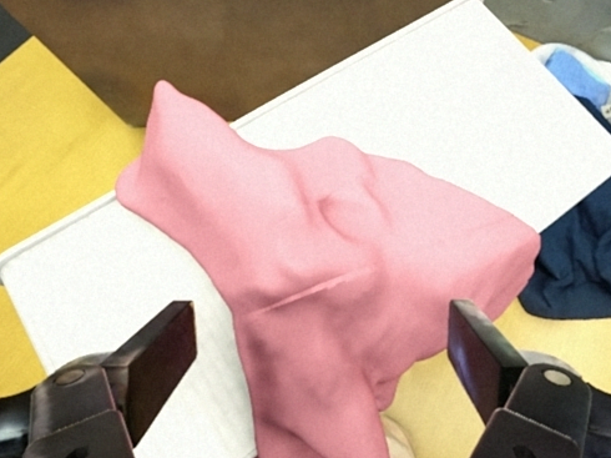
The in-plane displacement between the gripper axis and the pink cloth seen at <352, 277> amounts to 1 cm right and 1 cm up.
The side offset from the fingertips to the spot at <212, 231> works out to 5 cm left.
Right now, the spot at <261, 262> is 3 cm from the gripper tips.
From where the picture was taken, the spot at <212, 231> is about 15 cm away.
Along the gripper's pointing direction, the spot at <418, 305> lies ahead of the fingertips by 4 cm.
